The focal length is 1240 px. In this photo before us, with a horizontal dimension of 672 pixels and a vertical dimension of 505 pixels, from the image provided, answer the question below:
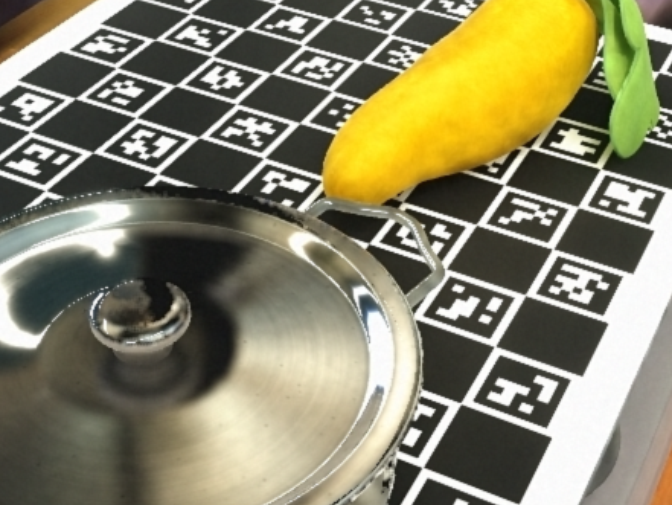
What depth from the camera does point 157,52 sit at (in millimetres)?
369

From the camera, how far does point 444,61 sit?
0.31 metres

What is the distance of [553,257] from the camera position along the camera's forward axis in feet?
0.97

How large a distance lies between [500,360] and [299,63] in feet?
0.45

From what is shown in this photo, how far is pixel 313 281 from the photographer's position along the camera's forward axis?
239mm

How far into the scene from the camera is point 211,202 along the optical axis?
254 millimetres

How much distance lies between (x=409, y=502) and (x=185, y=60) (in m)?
0.18

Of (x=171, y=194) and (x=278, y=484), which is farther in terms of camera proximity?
(x=171, y=194)

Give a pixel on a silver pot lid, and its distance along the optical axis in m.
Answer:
(226,359), 0.217 m

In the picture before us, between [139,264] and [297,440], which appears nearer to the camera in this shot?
[297,440]

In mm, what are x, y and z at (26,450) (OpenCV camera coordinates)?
(-50, 32, 202)

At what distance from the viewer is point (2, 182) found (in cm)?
31.3

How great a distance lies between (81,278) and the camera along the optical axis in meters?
0.23

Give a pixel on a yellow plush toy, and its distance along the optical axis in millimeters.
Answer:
[499,81], 308 millimeters

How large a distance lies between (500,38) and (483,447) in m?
0.12

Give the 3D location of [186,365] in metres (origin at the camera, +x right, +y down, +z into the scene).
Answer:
(-0.026, 0.020, 0.216)

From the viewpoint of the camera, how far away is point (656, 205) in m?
0.32

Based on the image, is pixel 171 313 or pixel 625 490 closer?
pixel 171 313

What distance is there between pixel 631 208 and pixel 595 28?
0.05m
